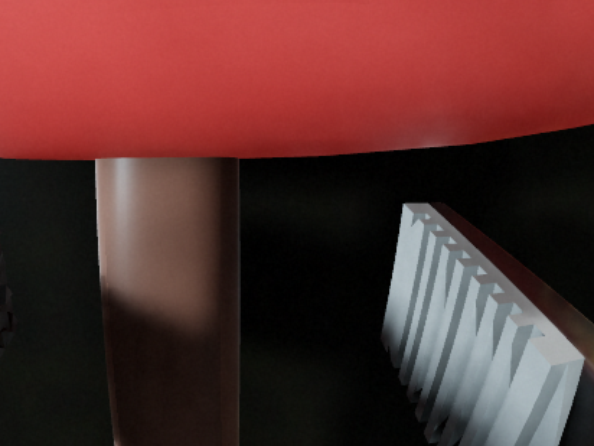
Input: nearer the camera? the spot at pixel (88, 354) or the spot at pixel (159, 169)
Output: Looks like the spot at pixel (159, 169).
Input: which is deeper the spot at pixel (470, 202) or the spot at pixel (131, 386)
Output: The farther one is the spot at pixel (470, 202).
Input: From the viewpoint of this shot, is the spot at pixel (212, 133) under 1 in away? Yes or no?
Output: no
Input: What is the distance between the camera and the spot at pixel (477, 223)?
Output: 4.0 in from the camera.
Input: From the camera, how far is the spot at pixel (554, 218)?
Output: Roughly 4.1 in.
